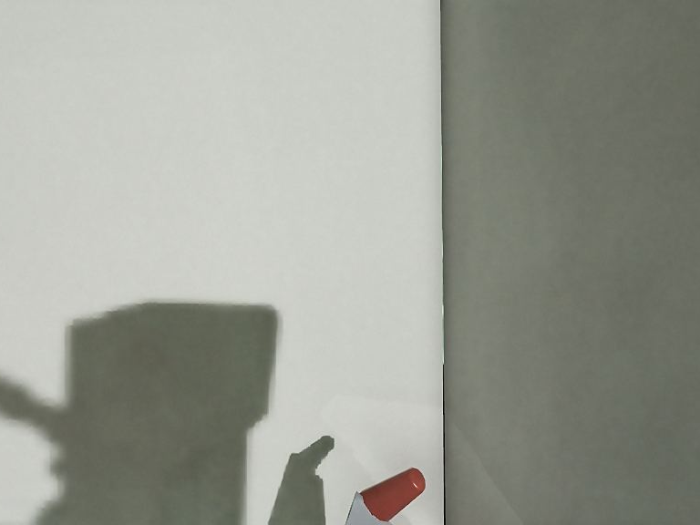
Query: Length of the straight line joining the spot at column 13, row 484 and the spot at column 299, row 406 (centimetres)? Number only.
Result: 7.4
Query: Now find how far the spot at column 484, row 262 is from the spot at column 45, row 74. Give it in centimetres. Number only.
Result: 9.8
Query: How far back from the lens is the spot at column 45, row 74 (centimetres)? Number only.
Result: 10.3
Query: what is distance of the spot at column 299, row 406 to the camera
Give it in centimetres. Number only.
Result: 12.1
